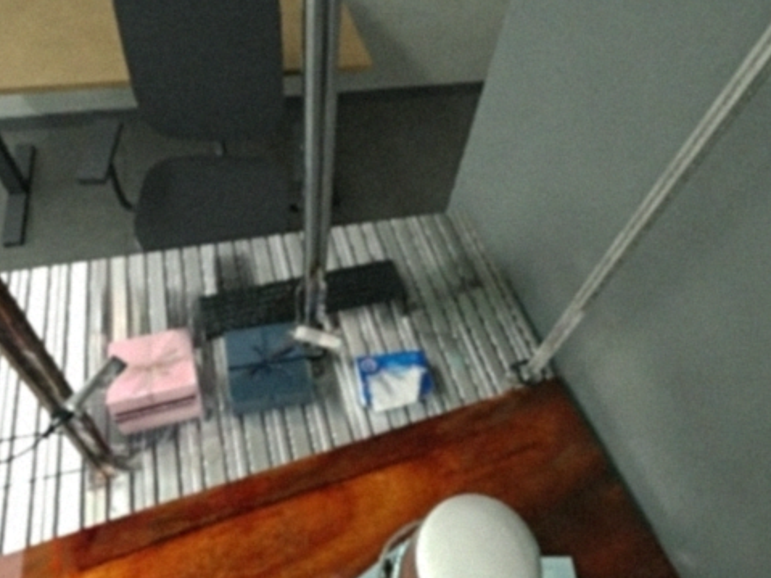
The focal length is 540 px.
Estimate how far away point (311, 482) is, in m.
0.980
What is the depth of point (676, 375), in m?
0.864
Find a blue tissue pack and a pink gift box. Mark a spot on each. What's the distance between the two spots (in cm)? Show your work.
Blue tissue pack: at (383, 383), depth ≈ 105.3 cm
Pink gift box: at (160, 367), depth ≈ 97.4 cm
Offset across the image ≈ 41.0 cm
Depth offset = 105.3 − 97.4 = 7.9 cm
Total distance = √(offset across the image² + depth offset²) = √(41.0² + 7.9²) = 41.8 cm
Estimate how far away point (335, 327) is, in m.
1.184
